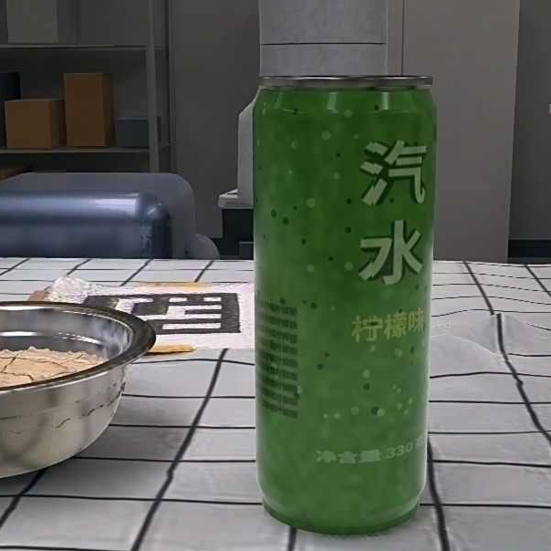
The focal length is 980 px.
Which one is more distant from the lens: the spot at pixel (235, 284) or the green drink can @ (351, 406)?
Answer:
spot at pixel (235, 284)
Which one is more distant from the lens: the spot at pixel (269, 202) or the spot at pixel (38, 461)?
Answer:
spot at pixel (38, 461)
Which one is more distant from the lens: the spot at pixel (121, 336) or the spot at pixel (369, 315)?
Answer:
spot at pixel (121, 336)
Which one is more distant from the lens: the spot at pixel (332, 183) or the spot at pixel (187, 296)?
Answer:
spot at pixel (187, 296)
